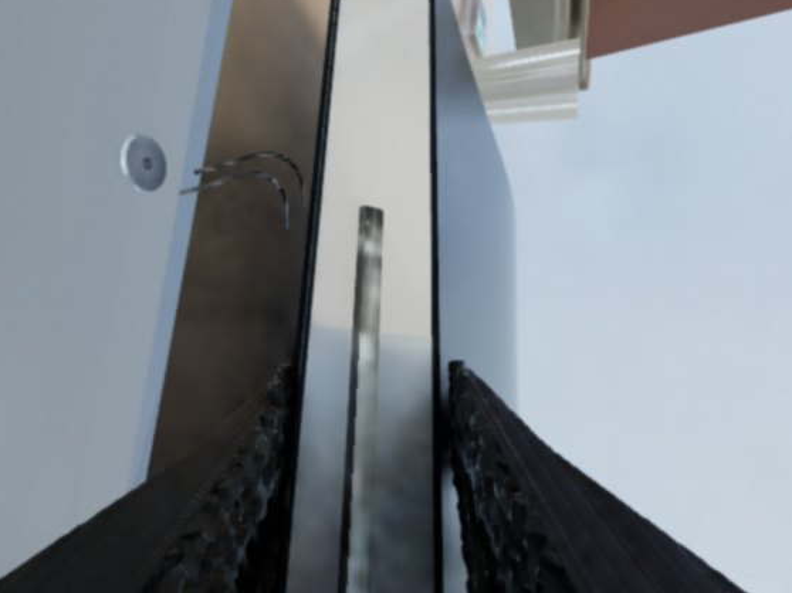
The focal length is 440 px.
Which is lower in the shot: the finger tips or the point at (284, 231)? The finger tips.
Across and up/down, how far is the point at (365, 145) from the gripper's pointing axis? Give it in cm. 0.3 cm to the left and 4.6 cm up.
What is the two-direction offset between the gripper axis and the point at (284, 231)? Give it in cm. 4.5 cm to the left and 1.3 cm down.
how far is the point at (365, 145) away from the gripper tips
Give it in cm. ~5.7 cm.
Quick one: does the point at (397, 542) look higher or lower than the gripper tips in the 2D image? Lower.
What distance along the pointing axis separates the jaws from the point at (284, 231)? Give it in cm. ~11.2 cm.
